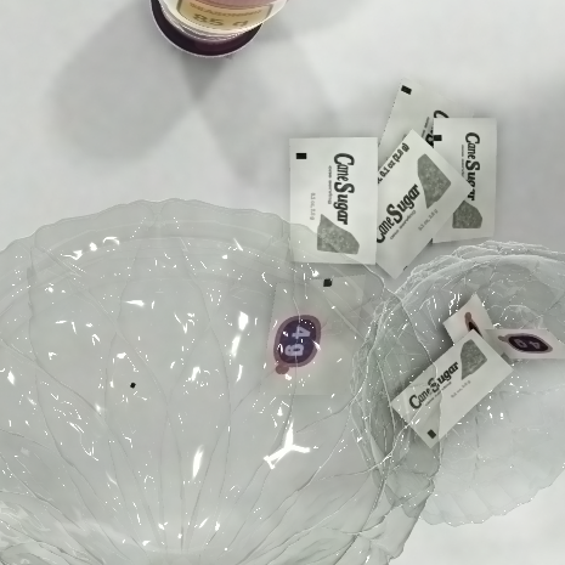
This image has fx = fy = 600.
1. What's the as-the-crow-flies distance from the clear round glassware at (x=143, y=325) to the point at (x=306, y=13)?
18.4 centimeters
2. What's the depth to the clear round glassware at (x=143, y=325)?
10.7 centimeters
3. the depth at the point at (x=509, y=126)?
27.1 centimeters
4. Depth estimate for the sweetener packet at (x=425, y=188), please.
26.1 centimeters
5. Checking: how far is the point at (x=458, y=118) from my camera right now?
25.8 centimeters
